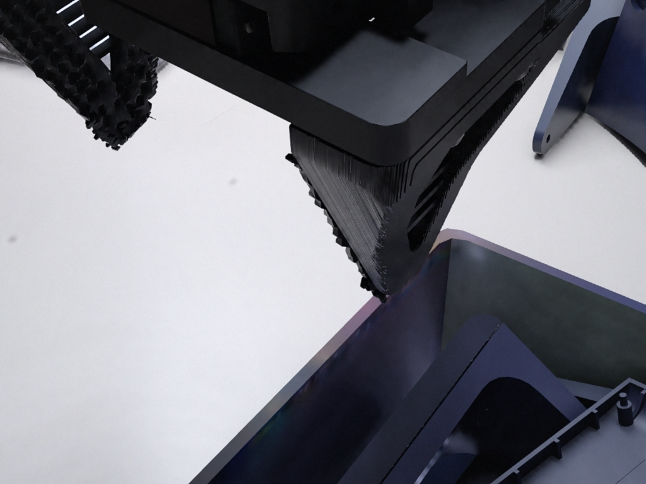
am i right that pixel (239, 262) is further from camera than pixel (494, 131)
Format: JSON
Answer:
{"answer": true}
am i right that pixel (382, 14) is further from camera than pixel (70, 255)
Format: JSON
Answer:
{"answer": false}
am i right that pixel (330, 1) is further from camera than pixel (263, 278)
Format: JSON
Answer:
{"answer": false}
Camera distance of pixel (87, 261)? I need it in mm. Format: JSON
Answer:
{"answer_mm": 478}
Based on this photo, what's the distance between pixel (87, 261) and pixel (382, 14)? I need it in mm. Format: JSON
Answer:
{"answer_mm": 361}
